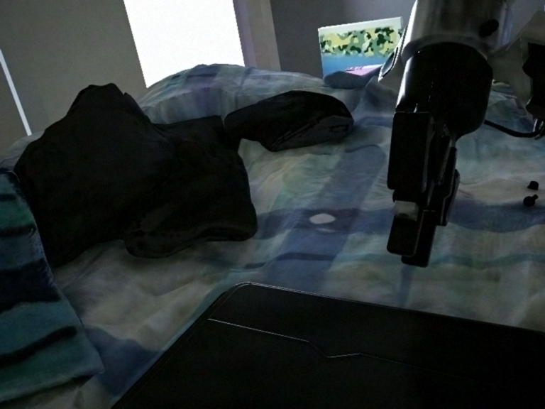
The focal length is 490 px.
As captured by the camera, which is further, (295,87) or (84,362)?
(295,87)

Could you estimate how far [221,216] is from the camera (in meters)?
0.587

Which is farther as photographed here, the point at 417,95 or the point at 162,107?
the point at 162,107

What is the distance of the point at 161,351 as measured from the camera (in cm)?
44.0

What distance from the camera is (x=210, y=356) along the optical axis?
0.388 metres

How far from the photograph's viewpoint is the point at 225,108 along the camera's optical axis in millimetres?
1025

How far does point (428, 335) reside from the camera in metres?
0.362

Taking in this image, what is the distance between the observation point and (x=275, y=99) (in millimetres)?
860

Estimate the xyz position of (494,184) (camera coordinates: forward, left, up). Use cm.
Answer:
(59.6, -27.2, 2.4)

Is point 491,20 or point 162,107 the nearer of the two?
point 491,20

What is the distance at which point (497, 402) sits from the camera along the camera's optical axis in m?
0.298

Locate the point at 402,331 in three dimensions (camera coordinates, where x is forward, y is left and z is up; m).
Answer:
(0.371, -0.099, -0.097)

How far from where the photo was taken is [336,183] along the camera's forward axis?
68.2 cm

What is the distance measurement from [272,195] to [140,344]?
306mm

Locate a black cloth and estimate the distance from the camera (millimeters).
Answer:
(296, 111), 815 millimeters

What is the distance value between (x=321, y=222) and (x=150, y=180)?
0.799 feet

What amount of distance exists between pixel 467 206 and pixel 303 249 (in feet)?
0.626

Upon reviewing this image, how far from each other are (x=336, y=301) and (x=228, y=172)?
0.322m
